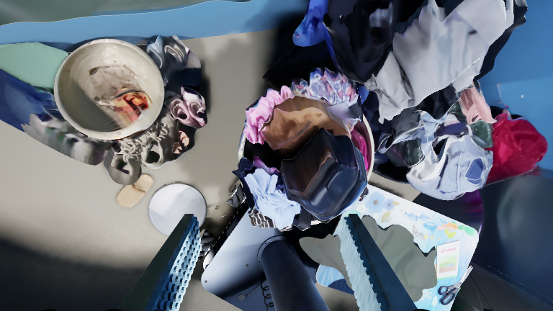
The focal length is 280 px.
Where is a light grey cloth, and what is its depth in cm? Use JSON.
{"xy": [415, 72], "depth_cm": 67.8}
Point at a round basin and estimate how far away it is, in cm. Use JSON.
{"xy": [78, 100], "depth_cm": 119.5}
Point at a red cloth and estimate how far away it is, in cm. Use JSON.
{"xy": [518, 152], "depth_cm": 124.4}
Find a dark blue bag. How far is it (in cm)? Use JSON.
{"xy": [329, 164], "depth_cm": 73.8}
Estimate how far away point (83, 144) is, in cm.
126.0
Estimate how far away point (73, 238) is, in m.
1.336
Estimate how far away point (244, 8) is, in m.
1.089
